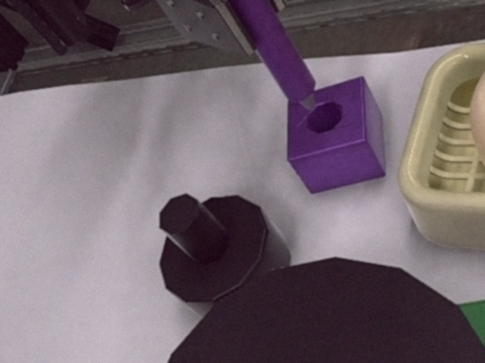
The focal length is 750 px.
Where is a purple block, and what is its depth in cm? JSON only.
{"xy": [342, 127], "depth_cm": 34.6}
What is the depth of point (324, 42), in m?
1.29
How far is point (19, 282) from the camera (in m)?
0.45
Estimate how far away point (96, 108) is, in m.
0.49
